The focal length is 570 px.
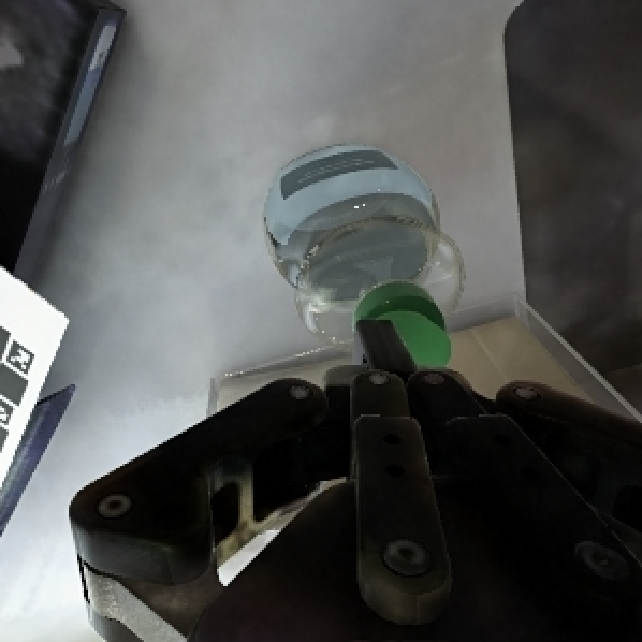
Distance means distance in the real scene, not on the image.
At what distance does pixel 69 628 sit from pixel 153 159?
494 millimetres

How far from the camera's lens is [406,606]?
67 mm

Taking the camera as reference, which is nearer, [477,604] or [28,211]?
[477,604]

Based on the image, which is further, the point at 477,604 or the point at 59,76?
the point at 59,76

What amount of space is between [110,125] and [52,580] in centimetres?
43.6

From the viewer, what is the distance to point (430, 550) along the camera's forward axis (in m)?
0.073

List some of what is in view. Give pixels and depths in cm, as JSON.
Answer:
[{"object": "dish soap bottle", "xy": [336, 256], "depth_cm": 21.1}]

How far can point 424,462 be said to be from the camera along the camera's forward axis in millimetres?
92

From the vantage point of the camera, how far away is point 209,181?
0.375 meters

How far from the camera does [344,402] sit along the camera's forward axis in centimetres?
12.8

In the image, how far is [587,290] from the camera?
632 millimetres

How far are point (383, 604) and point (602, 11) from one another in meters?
0.575

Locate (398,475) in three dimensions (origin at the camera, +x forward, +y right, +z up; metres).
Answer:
(0.088, 0.012, -0.024)

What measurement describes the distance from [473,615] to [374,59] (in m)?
0.343

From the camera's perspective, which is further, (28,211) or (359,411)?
(28,211)

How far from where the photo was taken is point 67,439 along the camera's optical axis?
1.489 feet

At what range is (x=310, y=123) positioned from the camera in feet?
1.203

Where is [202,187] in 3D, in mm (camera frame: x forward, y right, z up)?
(377, -79, 87)
